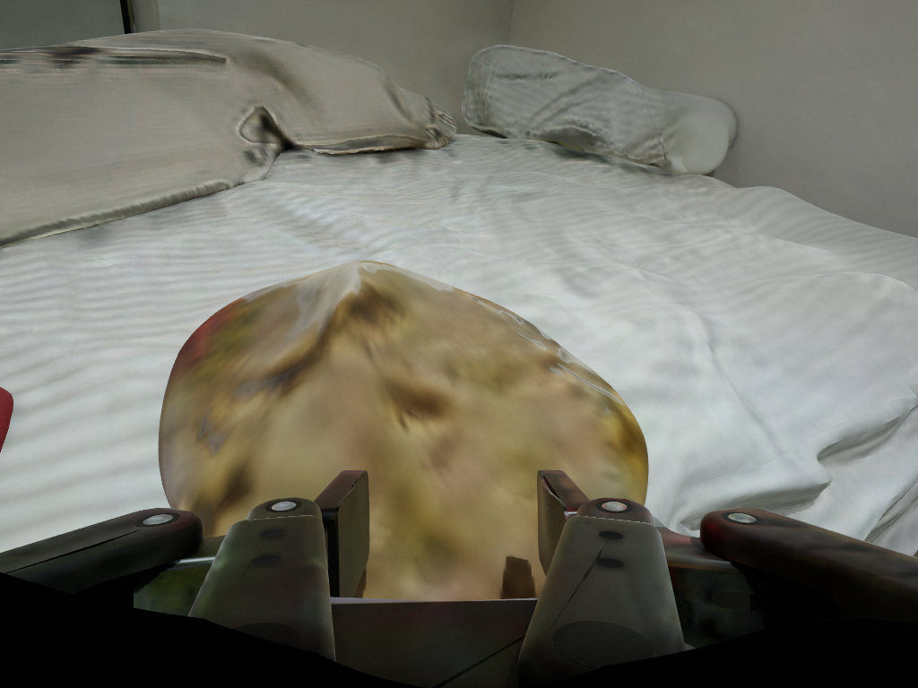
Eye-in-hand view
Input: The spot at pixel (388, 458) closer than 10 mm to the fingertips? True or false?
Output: False.
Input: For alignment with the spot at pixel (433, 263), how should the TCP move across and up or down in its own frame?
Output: Left 23 mm / up 122 mm.
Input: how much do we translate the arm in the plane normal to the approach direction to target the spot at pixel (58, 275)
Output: Left 305 mm / up 98 mm.
